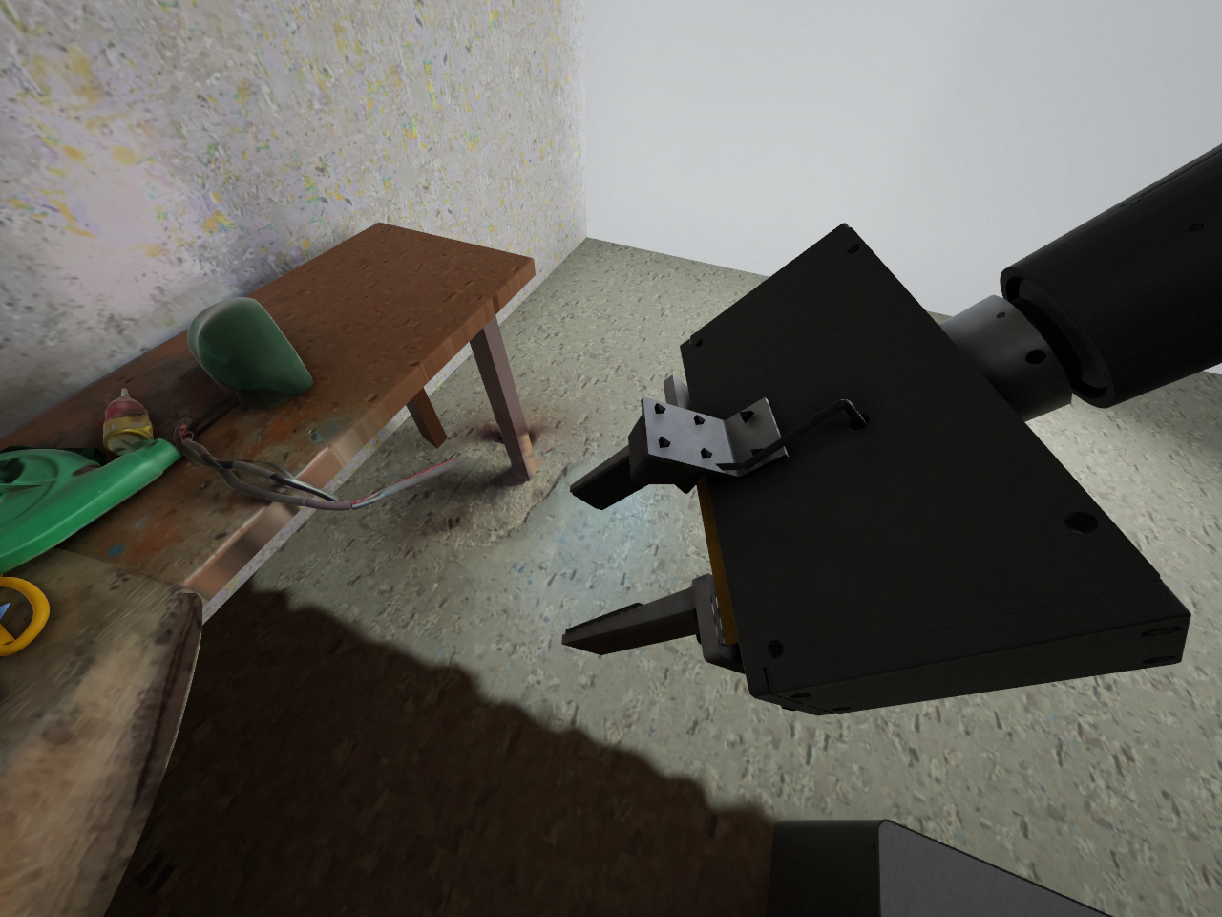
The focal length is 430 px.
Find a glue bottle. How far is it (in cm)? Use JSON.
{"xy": [122, 439], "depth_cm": 42.6}
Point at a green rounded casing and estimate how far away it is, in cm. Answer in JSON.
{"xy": [226, 328], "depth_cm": 47.6}
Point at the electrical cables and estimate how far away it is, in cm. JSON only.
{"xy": [236, 485], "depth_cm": 40.5}
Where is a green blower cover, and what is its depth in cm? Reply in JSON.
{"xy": [35, 512], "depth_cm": 36.5}
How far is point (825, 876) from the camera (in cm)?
42.9
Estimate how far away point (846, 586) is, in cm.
11.0
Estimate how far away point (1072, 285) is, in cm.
10.4
